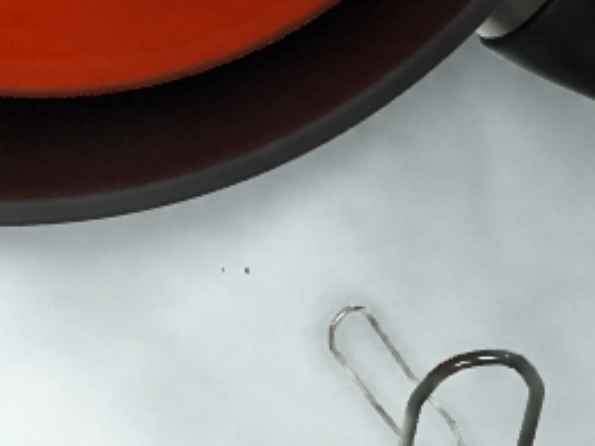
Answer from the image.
The estimated depth of the spot at pixel column 266, row 1 from the camera is 0.284 m.
Measured point to point, the spot at pixel column 241, row 344 and the spot at pixel column 472, row 172 are 0.087 m apart.
The spot at pixel column 147, row 234 sits 0.328 m from the camera.
From where the picture was taken, the spot at pixel column 541, row 117 is about 0.360 m away.
